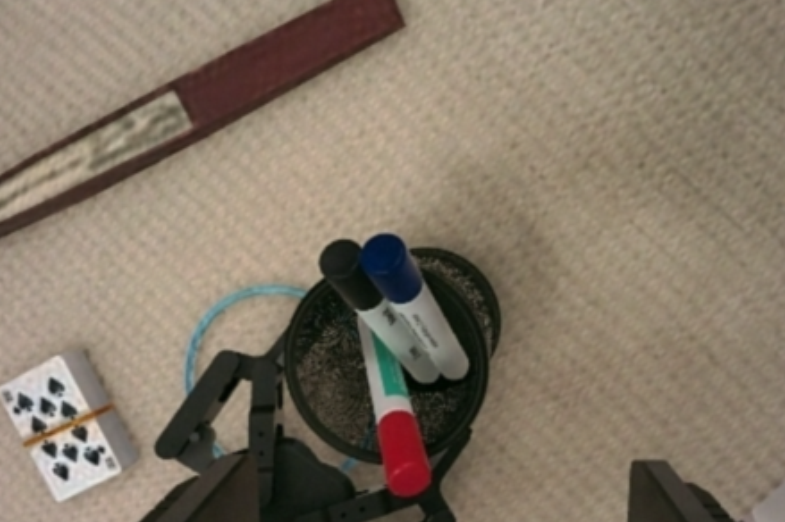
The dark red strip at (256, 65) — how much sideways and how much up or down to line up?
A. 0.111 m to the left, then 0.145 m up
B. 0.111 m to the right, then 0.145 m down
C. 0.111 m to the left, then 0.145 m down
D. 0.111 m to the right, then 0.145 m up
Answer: A
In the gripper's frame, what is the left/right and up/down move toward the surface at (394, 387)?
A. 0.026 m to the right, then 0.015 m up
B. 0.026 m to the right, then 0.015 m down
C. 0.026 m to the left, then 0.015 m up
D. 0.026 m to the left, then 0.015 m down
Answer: D
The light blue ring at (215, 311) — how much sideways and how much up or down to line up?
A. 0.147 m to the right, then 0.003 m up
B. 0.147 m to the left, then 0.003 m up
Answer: B
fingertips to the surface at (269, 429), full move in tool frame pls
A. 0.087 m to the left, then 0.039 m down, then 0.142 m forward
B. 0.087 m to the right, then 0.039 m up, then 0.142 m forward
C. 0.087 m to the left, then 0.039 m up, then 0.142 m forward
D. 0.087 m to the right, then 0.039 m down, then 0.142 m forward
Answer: A
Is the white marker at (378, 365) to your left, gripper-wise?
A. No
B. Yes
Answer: B
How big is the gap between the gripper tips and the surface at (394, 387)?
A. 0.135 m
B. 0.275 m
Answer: A
